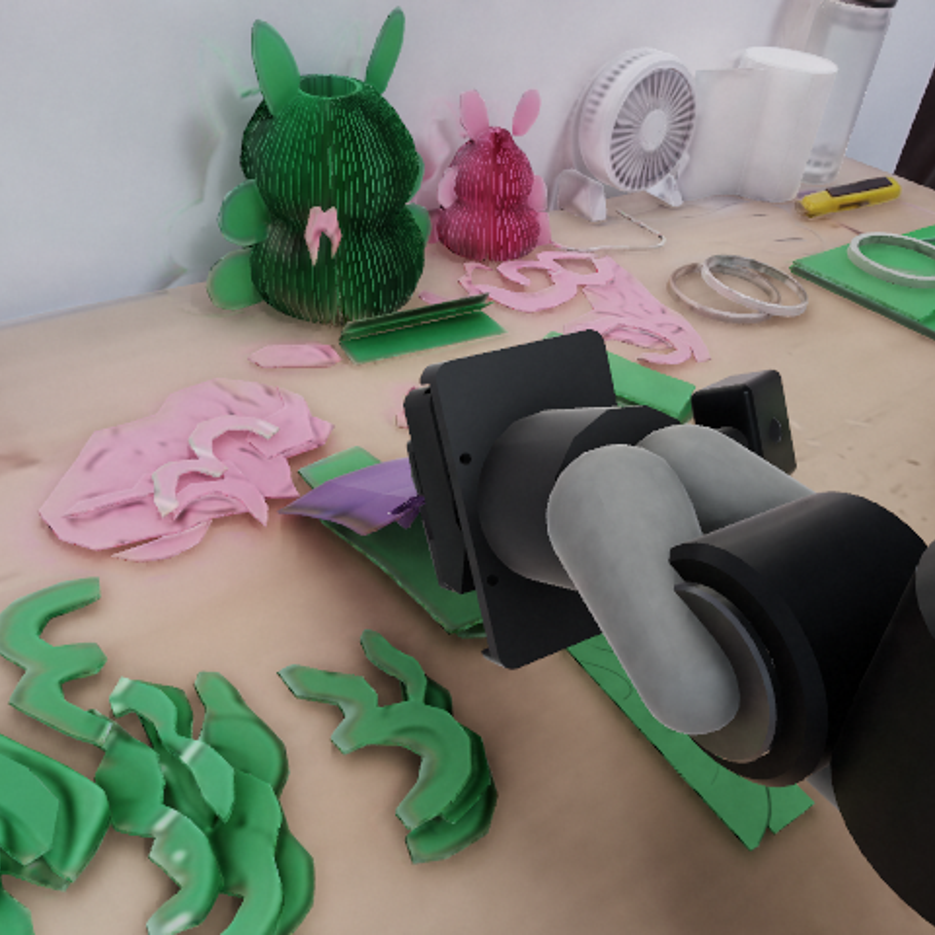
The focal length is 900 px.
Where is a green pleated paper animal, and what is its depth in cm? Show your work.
Location: (326, 246)
Edges: (241, 146), (422, 176)
Size in the image = √((422 − 241)² + (176 − 146)²) = 183 px
Actual size ≈ 11.3 cm
Distance from the camera = focal length × actual size / size in the image = 900 × 11.3 / 183 = 55.6 cm
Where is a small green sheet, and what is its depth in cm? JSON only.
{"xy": [906, 300], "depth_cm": 68.4}
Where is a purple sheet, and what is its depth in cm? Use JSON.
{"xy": [367, 513], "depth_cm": 37.7}
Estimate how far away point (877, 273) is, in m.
0.709
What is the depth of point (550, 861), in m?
0.317
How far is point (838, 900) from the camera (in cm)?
31.6
